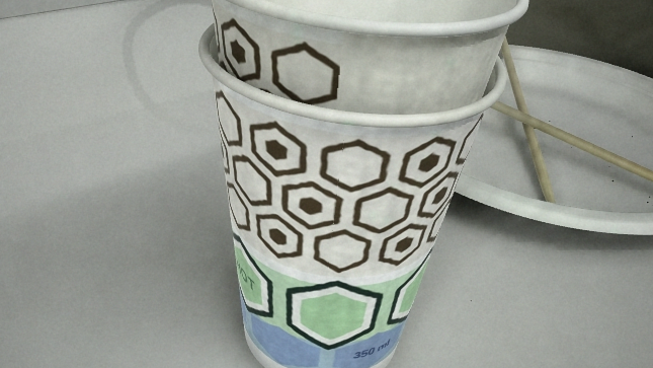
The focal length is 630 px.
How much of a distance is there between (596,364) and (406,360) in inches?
2.90

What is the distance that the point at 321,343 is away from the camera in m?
0.205

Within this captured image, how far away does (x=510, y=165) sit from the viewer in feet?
1.172

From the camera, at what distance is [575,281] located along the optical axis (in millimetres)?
281

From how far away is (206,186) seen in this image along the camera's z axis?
319 mm

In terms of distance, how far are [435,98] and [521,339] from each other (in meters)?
0.136

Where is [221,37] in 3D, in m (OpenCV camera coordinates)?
(-0.027, -0.038, 0.164)

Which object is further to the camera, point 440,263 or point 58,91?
point 58,91

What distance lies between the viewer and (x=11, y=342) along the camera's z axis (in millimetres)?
227

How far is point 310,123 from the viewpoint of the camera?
0.152m

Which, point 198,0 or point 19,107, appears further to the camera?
point 198,0

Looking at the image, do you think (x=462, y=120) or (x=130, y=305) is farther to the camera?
(x=130, y=305)

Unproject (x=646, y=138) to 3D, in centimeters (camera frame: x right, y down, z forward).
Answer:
(20.3, -2.9, 40.1)

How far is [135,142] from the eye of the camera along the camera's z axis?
349 mm

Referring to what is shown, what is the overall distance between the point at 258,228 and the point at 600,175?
24.5 cm

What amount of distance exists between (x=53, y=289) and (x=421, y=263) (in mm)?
149

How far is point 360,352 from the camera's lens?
21.1 centimetres
